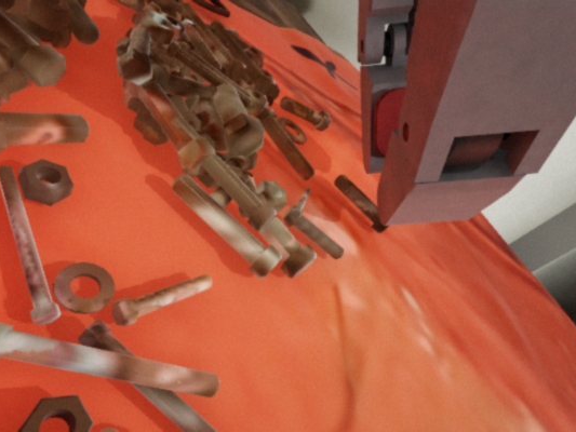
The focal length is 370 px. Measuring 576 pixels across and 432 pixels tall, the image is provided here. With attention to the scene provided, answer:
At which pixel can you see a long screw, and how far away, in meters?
(189, 379), 0.070 meters

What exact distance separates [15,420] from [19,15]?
11.4cm

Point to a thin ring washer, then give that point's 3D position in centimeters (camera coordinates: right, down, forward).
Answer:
(65, 274), at (-4.6, 1.2, 7.6)

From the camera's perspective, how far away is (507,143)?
0.113 meters

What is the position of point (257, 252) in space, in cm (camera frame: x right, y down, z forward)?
(-0.9, 1.1, 10.8)

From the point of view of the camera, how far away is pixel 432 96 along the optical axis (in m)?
0.090

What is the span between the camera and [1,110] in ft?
0.317

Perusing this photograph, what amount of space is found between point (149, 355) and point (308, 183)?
0.112 metres

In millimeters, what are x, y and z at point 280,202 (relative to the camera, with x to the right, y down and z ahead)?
(-3, -5, 133)

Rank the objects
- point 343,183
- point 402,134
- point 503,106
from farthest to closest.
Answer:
point 343,183 → point 402,134 → point 503,106

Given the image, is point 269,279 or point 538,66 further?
point 269,279

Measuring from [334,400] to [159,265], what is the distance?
0.197ft

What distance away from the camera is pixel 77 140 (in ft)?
0.322

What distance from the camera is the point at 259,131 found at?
127 millimetres

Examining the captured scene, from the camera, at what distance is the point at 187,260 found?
0.103 m

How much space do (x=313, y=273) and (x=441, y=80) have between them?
0.074 meters

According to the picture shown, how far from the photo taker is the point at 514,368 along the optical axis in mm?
177

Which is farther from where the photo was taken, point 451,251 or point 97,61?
point 451,251

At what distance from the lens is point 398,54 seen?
164 mm
